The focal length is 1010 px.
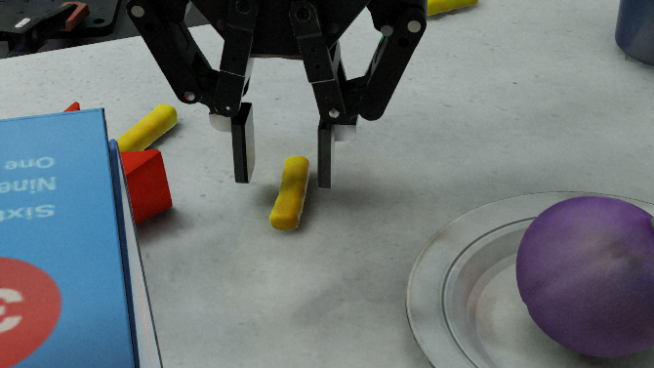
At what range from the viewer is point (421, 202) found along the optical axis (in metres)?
0.510

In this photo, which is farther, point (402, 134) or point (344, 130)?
point (402, 134)

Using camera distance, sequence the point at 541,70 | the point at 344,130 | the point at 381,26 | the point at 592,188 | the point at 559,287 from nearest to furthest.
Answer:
the point at 559,287 → the point at 381,26 → the point at 344,130 → the point at 592,188 → the point at 541,70

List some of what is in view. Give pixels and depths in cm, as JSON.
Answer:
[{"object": "purple toy vegetable", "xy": [610, 307], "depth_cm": 37.6}, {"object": "yellow french fry", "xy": [447, 4], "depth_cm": 68.4}]

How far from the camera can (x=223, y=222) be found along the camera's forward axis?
499 millimetres

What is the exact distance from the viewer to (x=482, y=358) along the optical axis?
0.412 metres

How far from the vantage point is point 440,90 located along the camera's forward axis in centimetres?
60.3

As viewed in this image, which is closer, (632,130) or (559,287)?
(559,287)

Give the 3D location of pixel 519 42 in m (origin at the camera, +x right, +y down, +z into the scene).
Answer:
(0.124, -0.091, 0.652)

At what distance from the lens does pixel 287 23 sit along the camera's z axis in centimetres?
44.8

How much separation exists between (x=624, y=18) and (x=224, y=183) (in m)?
0.275

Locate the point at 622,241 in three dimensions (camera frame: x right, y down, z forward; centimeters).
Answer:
(11.1, 2.2, 38.0)

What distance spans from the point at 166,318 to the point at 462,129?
21.1 centimetres

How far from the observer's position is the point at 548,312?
39.1 centimetres

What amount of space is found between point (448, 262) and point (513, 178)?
9.6 centimetres

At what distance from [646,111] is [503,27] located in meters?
0.129

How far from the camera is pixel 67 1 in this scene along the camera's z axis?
99.0cm

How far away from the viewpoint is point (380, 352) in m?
0.423
